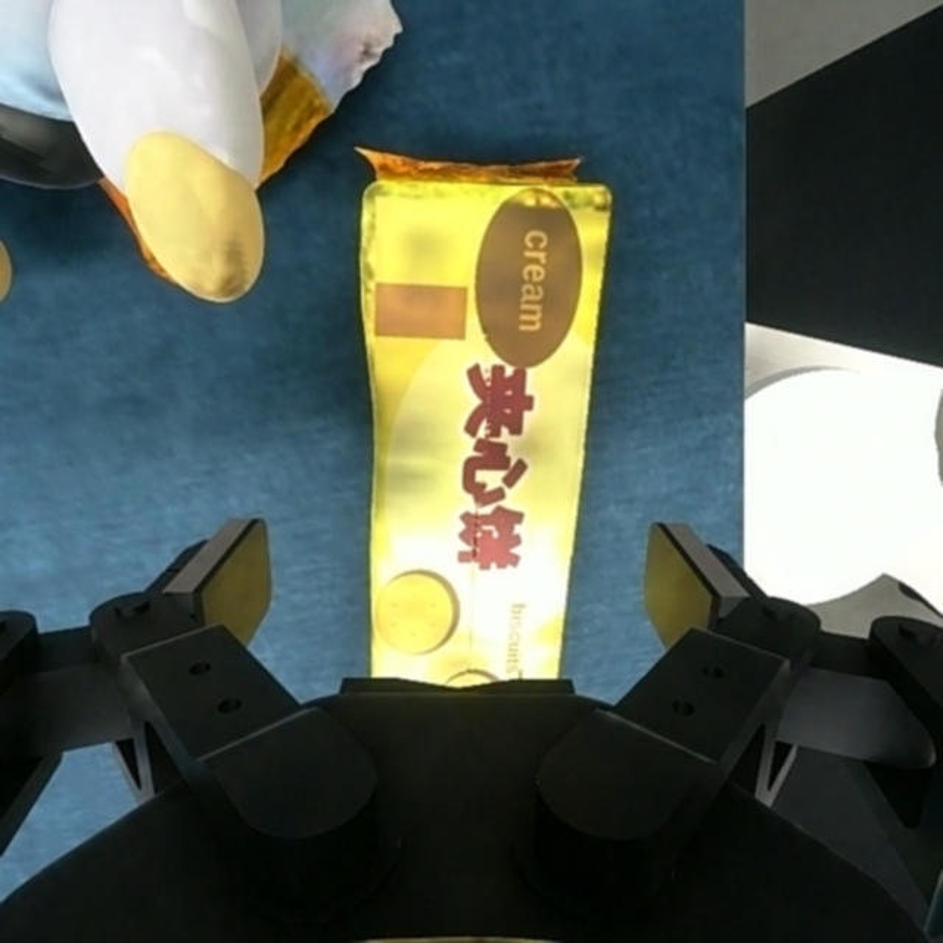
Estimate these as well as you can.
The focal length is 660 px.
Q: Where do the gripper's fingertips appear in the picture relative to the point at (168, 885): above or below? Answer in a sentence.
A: The gripper's fingertips appear above the point at (168, 885) in the picture.
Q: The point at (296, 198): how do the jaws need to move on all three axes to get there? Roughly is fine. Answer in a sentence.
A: In gripper coordinates, the offset from the fingertips to the point at (296, 198) is 5 centimetres left, 8 centimetres up and 6 centimetres forward.
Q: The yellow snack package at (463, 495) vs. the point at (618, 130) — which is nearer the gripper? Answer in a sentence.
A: From the fingertips, the nearer of the yellow snack package and the point at (618, 130) is the yellow snack package.
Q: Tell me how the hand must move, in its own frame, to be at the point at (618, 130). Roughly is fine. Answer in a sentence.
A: The hand-frame displacement from the fingertips to the point at (618, 130) is 4 centimetres right, 10 centimetres up and 6 centimetres forward.
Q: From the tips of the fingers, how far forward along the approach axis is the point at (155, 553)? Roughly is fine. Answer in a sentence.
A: Moving straight along its axis, the tool tip reaches the level of the point at (155, 553) after 6 centimetres.
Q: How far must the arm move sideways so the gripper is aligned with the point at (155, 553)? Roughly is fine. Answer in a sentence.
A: To line the gripper up with the point at (155, 553), it needs to move 10 centimetres left.
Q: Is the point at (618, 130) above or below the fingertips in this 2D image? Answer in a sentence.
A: In the 2D image, the point at (618, 130) is above the fingertips.
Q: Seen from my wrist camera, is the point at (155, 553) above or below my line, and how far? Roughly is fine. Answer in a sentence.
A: Viewed through the wrist-mounted camera, the point at (155, 553) is displaced vertically from the gripper's boresight by 3 centimetres down.
